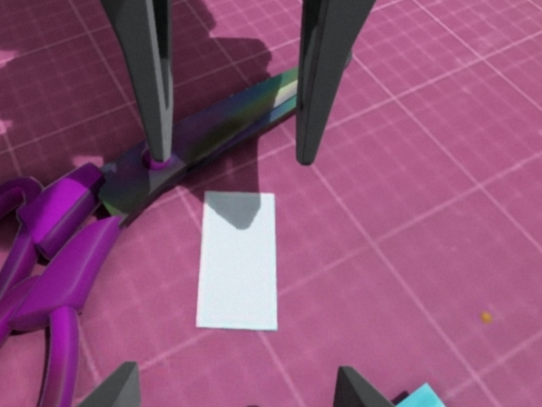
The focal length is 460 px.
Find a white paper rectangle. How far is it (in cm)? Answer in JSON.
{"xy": [224, 298], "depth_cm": 14.8}
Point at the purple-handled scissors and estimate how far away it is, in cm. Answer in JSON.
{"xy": [137, 186], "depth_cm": 16.0}
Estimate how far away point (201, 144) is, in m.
0.17
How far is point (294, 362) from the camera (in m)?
0.14
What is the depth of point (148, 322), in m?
0.14
